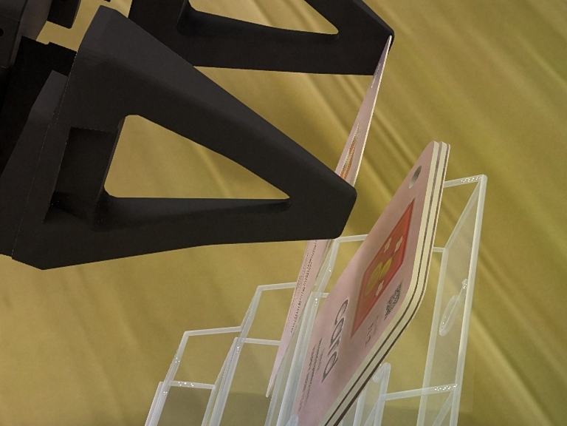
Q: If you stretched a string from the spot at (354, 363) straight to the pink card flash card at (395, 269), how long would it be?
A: 28 mm
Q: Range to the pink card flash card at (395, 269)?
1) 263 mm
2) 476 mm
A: 2) 476 mm
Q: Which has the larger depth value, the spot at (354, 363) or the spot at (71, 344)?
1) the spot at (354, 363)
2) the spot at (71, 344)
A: 2) the spot at (71, 344)
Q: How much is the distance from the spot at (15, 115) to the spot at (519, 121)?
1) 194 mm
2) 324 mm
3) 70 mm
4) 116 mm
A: 2) 324 mm
